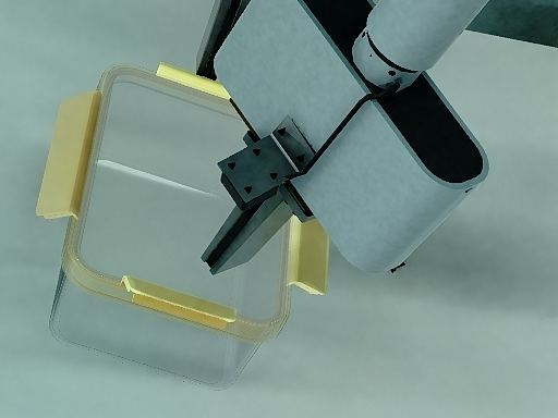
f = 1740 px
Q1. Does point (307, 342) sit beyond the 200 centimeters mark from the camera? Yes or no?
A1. no

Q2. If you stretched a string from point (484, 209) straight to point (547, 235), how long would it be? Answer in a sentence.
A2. A straight line from point (484, 209) to point (547, 235) would be 5 centimeters long.

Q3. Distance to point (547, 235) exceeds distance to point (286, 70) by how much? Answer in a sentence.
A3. From the camera, point (547, 235) is more distant than point (286, 70) by 37 centimeters.

